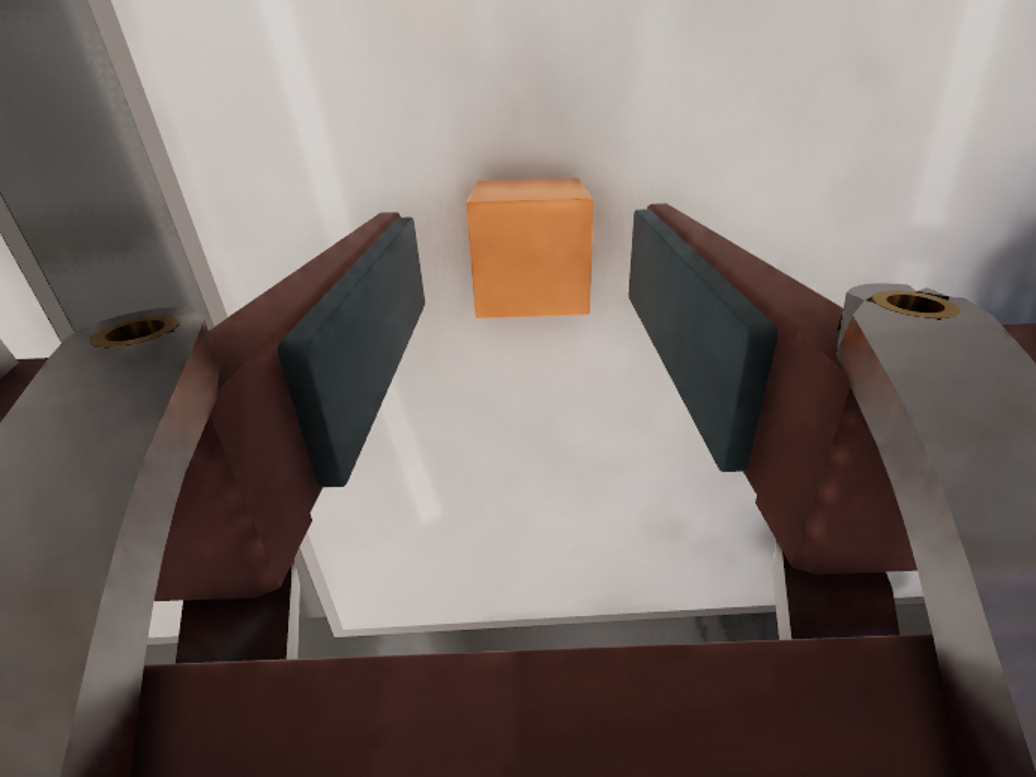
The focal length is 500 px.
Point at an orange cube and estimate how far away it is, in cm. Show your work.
Location: (526, 229)
Edge pixels: (470, 249), (591, 246)
Size in pixels = √((591 − 470)² + (249 − 246)²) = 121 px
Physical size ≈ 2.7 cm
Distance = focal length × physical size ÷ size in pixels = 500 × 2.7 ÷ 121 = 11.2 cm
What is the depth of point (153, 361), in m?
0.036
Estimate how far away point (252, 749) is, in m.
0.019
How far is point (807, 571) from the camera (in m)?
0.051
